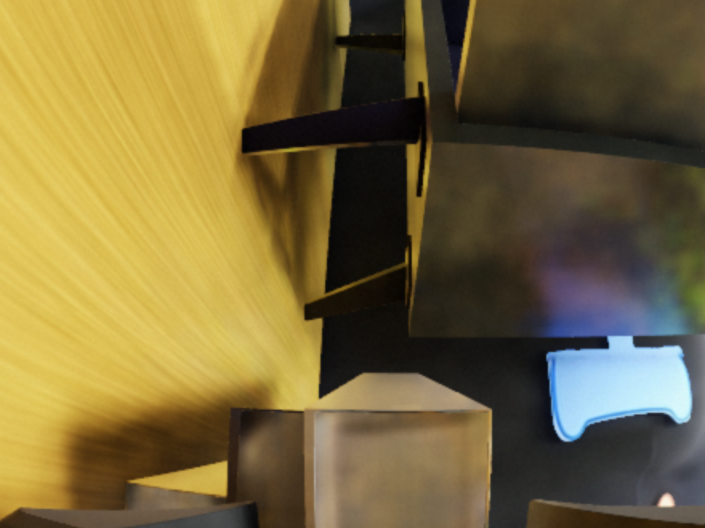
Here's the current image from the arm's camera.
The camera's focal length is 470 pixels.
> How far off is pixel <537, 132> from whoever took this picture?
24.9cm
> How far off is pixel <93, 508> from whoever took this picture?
12.0cm
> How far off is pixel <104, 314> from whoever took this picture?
14.1cm
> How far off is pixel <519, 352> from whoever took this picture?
66.8cm
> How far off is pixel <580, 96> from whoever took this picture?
23.7cm
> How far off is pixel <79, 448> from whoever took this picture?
11.9cm
